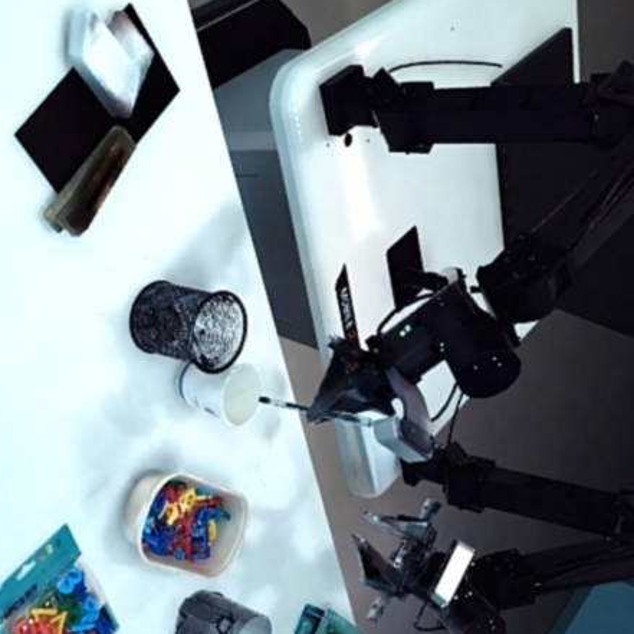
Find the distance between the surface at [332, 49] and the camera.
Roughly 131.8 centimetres.

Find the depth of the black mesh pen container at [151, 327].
Roughly 109.0 centimetres.

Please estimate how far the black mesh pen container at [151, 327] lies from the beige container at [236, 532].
Roughly 31.6 centimetres.

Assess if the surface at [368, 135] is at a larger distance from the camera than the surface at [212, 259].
Yes.

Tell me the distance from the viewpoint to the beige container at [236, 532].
Roughly 125.8 centimetres.

